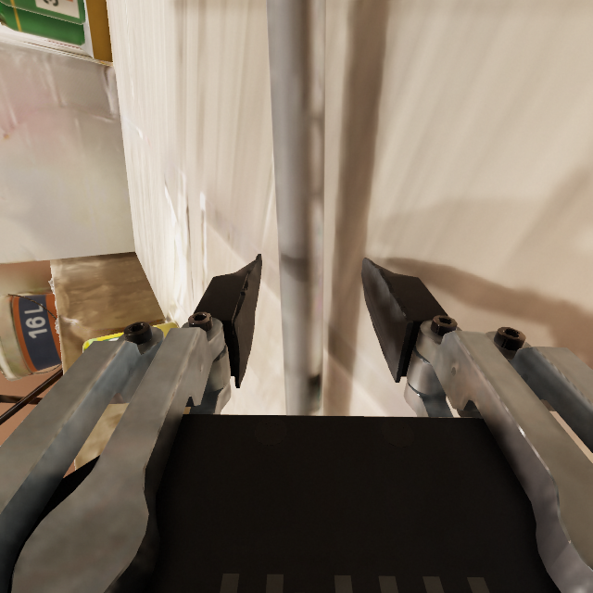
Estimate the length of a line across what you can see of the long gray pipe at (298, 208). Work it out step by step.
True span ≈ 2.1 cm
Edges: (276, 208), (324, 208)
Span in pixels = 324 − 276 = 48 px
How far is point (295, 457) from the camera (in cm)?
4.3
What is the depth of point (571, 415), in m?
0.047
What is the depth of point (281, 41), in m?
0.106
